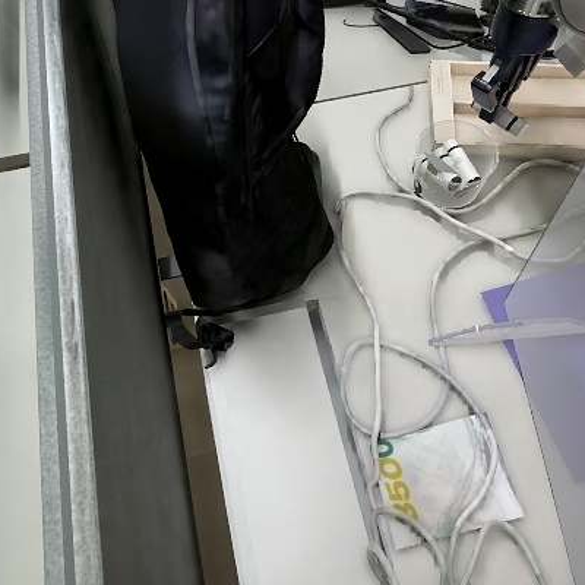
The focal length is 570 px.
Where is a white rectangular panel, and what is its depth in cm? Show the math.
Position in the image: (266, 398)
Endpoints: (238, 467), (343, 445)
Size in the image = sqrt((343 - 238)^2 + (467 - 445)^2) = 107 px
Real size: about 13.0 cm
Depth = focal length * real size / size in the image = 570 * 13.0 / 107 = 69.3 cm
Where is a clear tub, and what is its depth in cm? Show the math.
Position in the image: (481, 146)
Endpoints: (455, 119), (455, 207)
Size in the image = 207 - 119 = 88 px
Real size: about 12.8 cm
Depth = focal length * real size / size in the image = 570 * 12.8 / 88 = 82.9 cm
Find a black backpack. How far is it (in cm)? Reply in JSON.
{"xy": [233, 204], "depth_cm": 57.1}
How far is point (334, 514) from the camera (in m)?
0.666
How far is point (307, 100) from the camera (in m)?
0.505
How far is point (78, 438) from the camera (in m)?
0.312
